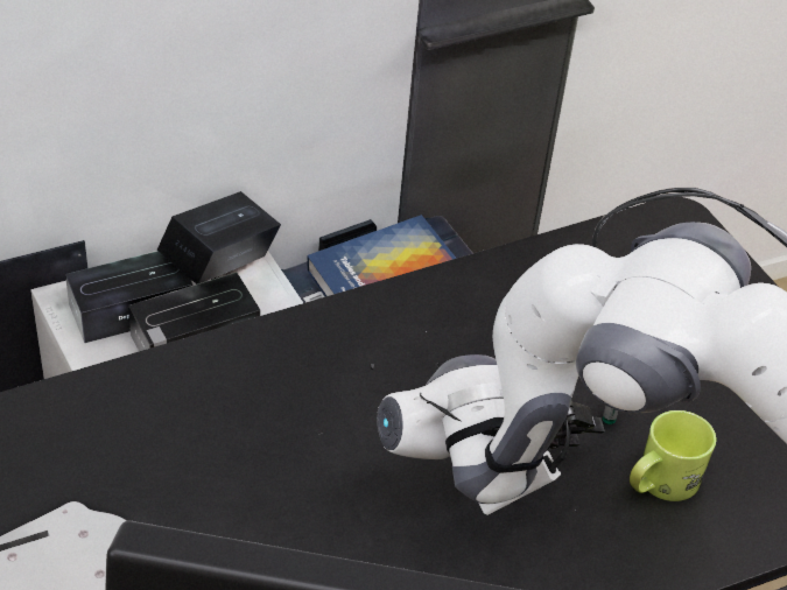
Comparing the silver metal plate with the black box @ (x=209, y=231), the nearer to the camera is the silver metal plate.
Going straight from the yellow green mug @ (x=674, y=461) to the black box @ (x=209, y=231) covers 0.9 metres.
